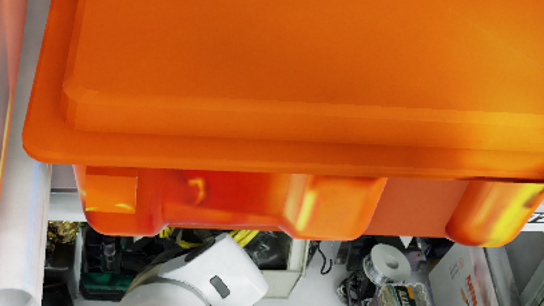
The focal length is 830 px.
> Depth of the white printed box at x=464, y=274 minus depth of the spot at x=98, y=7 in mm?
460 mm
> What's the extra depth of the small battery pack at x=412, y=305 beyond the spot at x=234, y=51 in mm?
470 mm
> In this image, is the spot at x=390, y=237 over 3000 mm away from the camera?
No
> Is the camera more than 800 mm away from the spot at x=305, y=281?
Yes
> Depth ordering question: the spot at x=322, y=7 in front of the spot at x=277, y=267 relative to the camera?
Yes
